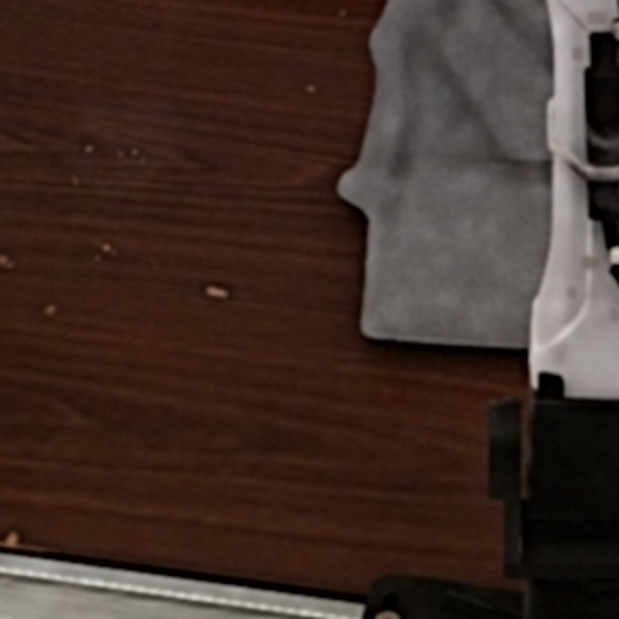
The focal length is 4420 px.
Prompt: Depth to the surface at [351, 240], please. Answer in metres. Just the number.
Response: 2.07

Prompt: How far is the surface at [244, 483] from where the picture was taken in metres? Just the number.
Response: 1.95

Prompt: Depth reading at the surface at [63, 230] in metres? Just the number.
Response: 2.08

